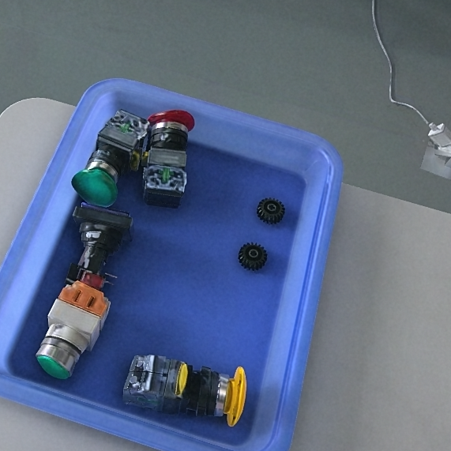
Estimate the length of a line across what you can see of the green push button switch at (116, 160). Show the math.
Real span ≈ 3.5 cm
Endpoints: (95, 149), (133, 170)
Apparent span = √((133 − 95)² + (170 − 149)²) = 43 px
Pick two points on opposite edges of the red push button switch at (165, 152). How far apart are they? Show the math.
Real span ≈ 7.7 cm
Endpoints: (158, 206), (172, 109)
Apparent span = √((172 − 158)² + (206 − 109)²) = 98 px
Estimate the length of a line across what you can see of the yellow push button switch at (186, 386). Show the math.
Real span ≈ 7.7 cm
Endpoints: (128, 376), (245, 398)
Apparent span = √((245 − 128)² + (398 − 376)²) = 119 px
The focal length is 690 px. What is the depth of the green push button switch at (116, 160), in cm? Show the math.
Depth = focal length × real span / apparent span = 690 × 3.5 / 43 = 56.2 cm
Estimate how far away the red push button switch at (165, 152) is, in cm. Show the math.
Depth = focal length × real span / apparent span = 690 × 7.7 / 98 = 54.2 cm
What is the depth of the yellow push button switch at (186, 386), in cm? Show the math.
Depth = focal length × real span / apparent span = 690 × 7.7 / 119 = 44.6 cm
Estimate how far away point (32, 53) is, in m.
1.608
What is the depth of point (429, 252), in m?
0.556
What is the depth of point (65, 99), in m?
1.548
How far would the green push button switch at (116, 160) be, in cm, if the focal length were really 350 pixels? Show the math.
Depth = focal length × real span / apparent span = 350 × 3.5 / 43 = 28.5 cm
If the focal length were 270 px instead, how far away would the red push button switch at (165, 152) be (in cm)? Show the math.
Depth = focal length × real span / apparent span = 270 × 7.7 / 98 = 21.2 cm
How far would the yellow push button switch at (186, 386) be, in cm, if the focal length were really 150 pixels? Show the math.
Depth = focal length × real span / apparent span = 150 × 7.7 / 119 = 9.7 cm
